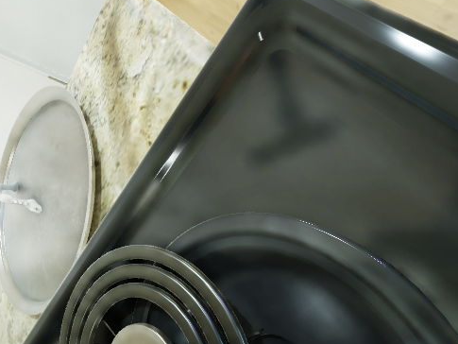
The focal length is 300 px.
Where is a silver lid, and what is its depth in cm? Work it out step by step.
Location: (42, 156)
Edges: (35, 314), (52, 86)
Size in pixels = sqrt((52 - 35)**2 + (314 - 86)**2) = 229 px
Real size ~ 30.9 cm
Depth = focal length * real size / size in pixels = 300 * 30.9 / 229 = 40.5 cm
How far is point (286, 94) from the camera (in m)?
0.14
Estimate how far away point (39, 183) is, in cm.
38.9
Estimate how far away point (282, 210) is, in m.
0.14
